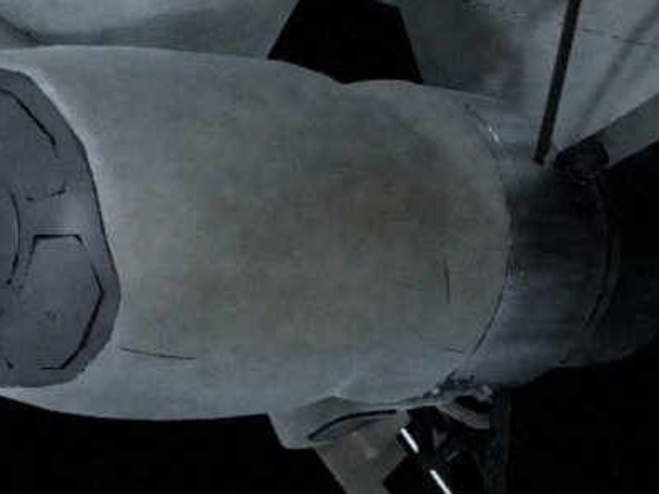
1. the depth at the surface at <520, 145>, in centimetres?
35.9 centimeters
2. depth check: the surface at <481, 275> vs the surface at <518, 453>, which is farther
The surface at <518, 453>
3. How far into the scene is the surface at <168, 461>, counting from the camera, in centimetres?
46.8 centimeters
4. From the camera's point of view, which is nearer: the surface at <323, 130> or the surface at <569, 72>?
The surface at <323, 130>
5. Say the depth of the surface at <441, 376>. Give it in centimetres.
35.1 centimeters
